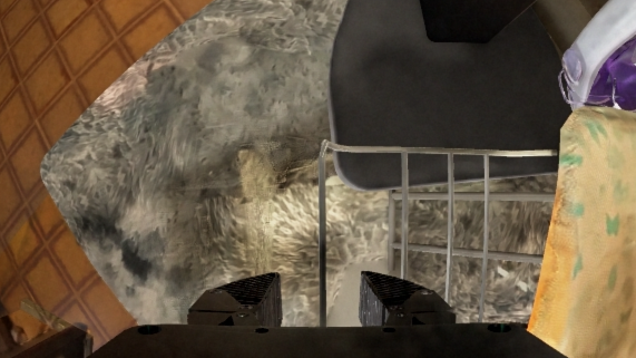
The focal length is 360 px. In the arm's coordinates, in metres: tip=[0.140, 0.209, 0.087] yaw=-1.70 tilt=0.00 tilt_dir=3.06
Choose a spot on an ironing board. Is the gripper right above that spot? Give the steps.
Ironing board: pixel (607, 306)
Going straight down, the gripper lands at: (320, 290)
Offset right in the image: about 0.209 m
Offset up in the image: about -0.026 m
Image right, in the arm's axes = (cos(yaw), sin(yaw)) = (cos(-1.70), sin(-1.70)) = (-0.129, -0.992)
Image up, in the arm's axes = (-sin(yaw), cos(yaw)) = (0.992, -0.129)
Move = offset right * image right + offset up * image up = 0.209 * (-0.129, -0.992) + (-0.026) * (0.992, -0.129) = (-0.053, -0.204) m
Goal = tip + move = (0.140, 0.209) + (-0.053, -0.204) = (0.087, 0.005) m
Distance to move = sqrt((-0.053)^2 + (-0.204)^2) = 0.211 m
Lined up (within 0.02 m)? 0.211 >= 0.02, so no
